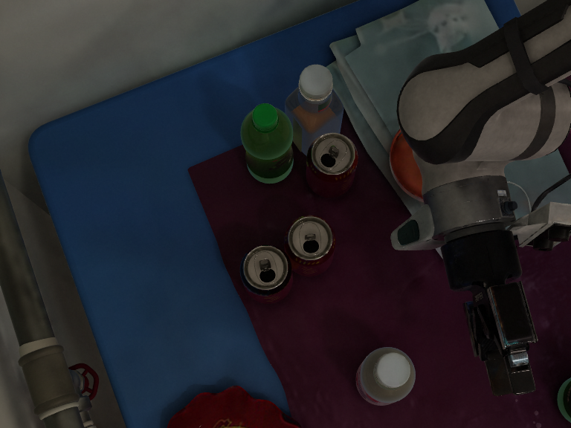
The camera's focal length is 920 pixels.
Depth comparison between point (108, 409) and the red drink can at (308, 235): which is farther? Answer: point (108, 409)
Estimate depth: the green cap drink bottle at (274, 154). [m] Roughly is fine. Answer: 1.13
What's the z-distance of point (320, 375) from the camera (m)? Roughly is fine. Answer: 1.21
I'd like the distance from the camera to point (505, 222). [m] Roughly is fine. Answer: 0.95
distance from camera to point (115, 209) (m)? Roughly is fine. Answer: 1.27
Using depth, how far is the red drink can at (308, 235) from the green cap drink bottle at (274, 154) (m)? Roughly is fine. Answer: 0.11
What is the distance between point (96, 231) and point (108, 409), measured point to point (m)? Roughly is fine. Answer: 0.43
